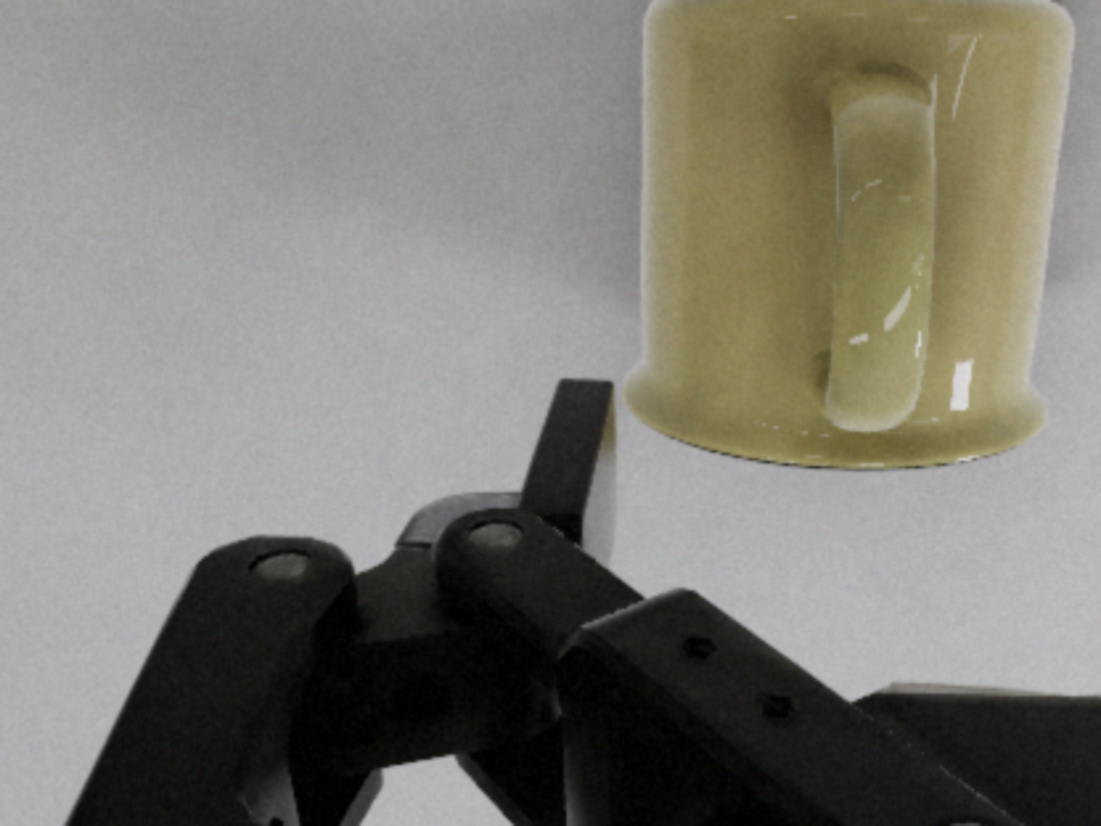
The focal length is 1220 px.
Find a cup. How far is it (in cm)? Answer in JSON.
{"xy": [885, 236], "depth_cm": 19.0}
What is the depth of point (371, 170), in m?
0.31
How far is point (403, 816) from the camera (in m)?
0.41
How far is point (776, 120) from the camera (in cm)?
21.9
